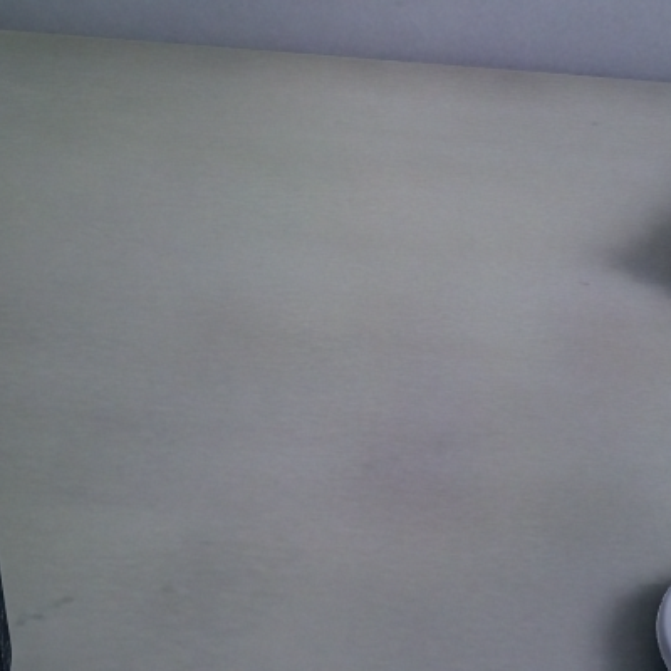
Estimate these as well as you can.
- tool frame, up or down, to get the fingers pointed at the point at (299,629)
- Down
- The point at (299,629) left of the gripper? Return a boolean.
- True
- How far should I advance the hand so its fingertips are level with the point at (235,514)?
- About 8.3 inches
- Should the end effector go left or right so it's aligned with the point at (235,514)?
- Left
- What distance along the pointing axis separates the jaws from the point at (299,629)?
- About 6.6 inches
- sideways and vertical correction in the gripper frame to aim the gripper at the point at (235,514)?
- 2.2 inches to the left / 4.7 inches down
